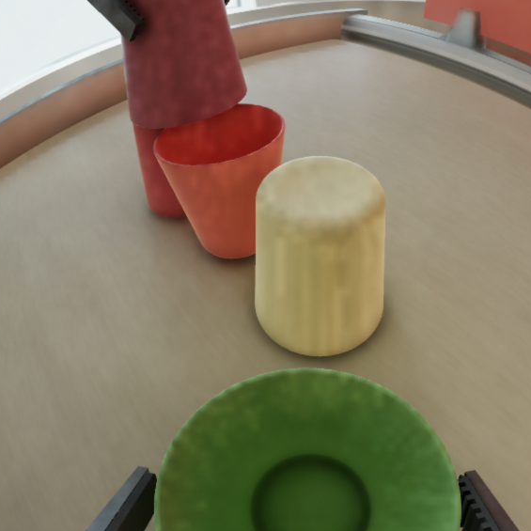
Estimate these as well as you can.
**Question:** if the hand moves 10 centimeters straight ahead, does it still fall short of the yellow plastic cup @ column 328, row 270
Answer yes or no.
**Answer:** No.

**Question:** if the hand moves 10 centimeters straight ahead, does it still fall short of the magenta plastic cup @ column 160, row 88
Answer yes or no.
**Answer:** No.

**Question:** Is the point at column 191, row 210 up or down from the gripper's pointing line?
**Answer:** Up.

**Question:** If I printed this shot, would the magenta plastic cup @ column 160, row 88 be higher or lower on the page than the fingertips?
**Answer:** Higher.

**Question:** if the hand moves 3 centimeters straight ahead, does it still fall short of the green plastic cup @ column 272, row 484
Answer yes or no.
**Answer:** Yes.

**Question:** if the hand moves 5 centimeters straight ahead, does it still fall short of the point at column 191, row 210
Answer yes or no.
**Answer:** Yes.

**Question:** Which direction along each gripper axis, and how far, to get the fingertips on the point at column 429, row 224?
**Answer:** 8.8 centimeters to the right, then 8.6 centimeters up, then 17.4 centimeters forward.

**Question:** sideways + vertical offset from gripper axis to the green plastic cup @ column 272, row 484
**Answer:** 1.7 centimeters to the left, then 3.5 centimeters down.

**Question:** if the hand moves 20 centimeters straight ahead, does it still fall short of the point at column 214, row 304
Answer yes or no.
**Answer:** No.

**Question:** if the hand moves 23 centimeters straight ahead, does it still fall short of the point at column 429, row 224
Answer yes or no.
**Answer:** No.

